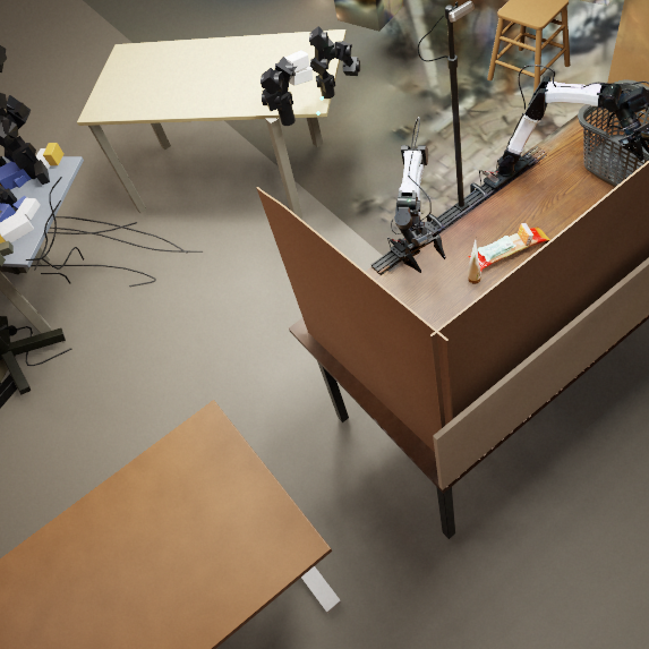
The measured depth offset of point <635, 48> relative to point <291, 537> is forty-six centimetres.
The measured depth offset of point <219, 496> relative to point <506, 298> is sixty-two centimetres.
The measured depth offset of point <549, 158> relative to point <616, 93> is fifty-five centimetres.
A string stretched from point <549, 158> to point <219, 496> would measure one hundred ninety-one centimetres.
